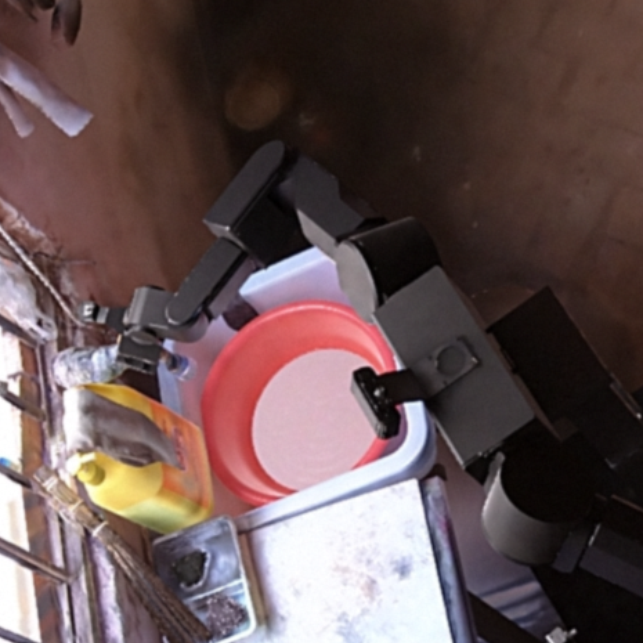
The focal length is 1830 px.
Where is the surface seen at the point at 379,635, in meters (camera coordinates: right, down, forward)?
(0.089, 0.481, 2.802)

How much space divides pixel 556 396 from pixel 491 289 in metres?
1.091

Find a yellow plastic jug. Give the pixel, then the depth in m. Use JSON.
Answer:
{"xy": [130, 492], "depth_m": 2.853}

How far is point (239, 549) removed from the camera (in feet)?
9.583

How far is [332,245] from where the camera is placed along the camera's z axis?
8.310 ft

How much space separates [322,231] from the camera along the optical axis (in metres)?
2.559

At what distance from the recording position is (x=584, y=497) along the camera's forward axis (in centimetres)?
221.9

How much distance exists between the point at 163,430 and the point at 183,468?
68mm

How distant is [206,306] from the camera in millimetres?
2693

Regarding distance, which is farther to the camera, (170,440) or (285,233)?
(170,440)

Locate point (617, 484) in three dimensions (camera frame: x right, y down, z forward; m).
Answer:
(0.530, 0.292, 3.267)

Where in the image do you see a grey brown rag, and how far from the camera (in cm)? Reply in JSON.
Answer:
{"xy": [120, 432], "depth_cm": 285.6}

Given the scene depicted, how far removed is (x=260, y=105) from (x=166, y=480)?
147.0 cm

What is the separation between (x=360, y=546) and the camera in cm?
287.1

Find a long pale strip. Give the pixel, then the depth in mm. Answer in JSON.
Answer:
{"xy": [46, 96], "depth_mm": 2921}

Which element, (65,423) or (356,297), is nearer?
(356,297)

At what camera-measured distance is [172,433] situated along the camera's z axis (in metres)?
2.973

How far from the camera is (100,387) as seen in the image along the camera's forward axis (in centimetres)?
288.6

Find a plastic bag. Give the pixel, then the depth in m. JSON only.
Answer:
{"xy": [25, 304], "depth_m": 3.002}

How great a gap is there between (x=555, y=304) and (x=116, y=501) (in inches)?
32.82

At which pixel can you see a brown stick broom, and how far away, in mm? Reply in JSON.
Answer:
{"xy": [169, 607], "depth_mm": 2876}

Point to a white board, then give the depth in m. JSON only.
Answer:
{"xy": [339, 563], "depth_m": 2.875}
